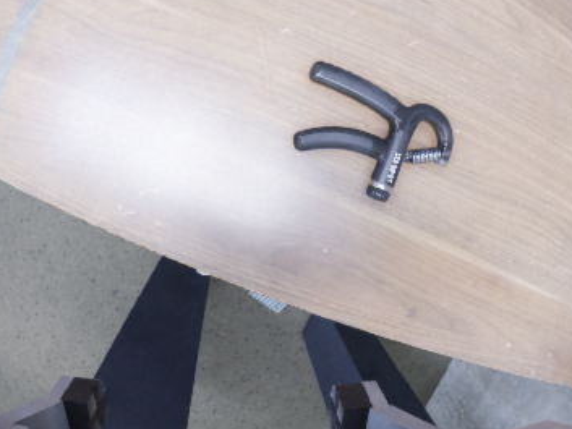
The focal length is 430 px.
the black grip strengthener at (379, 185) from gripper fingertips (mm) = 280
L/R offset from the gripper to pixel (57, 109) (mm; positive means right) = -168
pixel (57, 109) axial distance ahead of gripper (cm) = 26.0
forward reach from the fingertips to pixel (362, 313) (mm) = 263
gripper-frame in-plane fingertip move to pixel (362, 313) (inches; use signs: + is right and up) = (5.1, -3.7)
